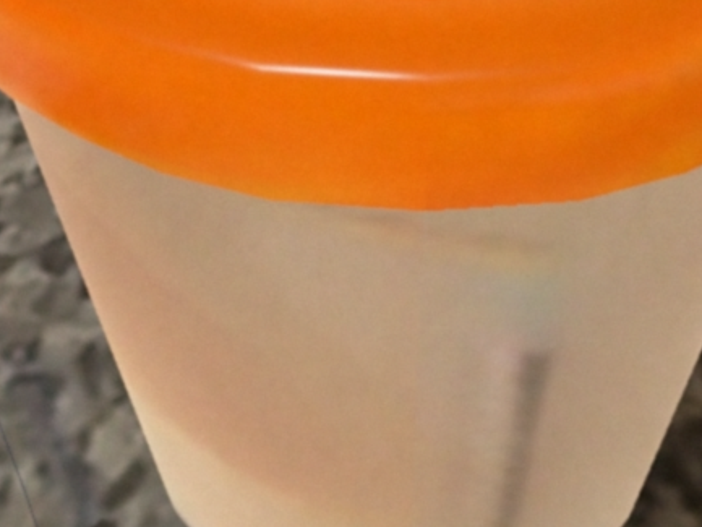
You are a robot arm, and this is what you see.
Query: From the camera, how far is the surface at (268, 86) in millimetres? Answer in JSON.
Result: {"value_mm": 64}
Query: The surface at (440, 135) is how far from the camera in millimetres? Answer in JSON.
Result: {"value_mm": 65}
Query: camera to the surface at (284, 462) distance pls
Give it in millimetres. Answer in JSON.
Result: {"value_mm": 113}
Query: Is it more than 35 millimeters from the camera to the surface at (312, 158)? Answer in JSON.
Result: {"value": true}
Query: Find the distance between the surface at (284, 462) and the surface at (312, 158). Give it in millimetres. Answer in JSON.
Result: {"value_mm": 53}
